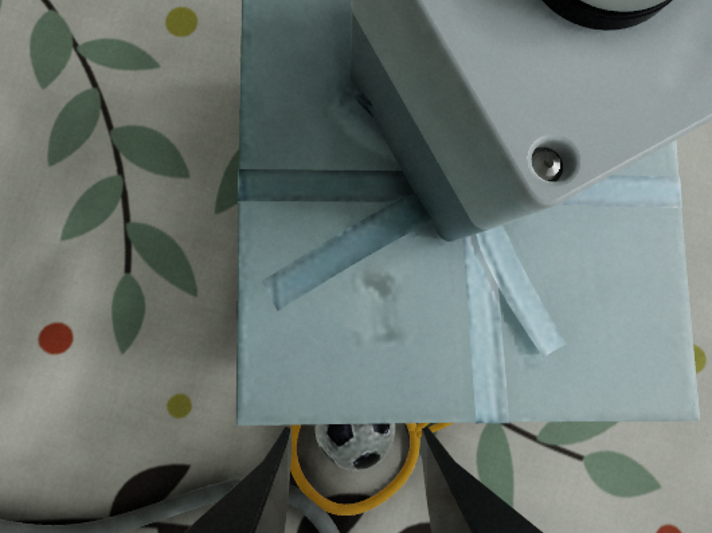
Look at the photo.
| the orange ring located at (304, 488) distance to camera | 21.4 centimetres |
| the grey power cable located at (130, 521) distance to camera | 21.0 centimetres |
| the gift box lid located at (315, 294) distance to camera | 15.3 centimetres |
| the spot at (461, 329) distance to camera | 15.5 centimetres |
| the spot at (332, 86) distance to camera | 15.6 centimetres |
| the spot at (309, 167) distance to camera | 15.5 centimetres |
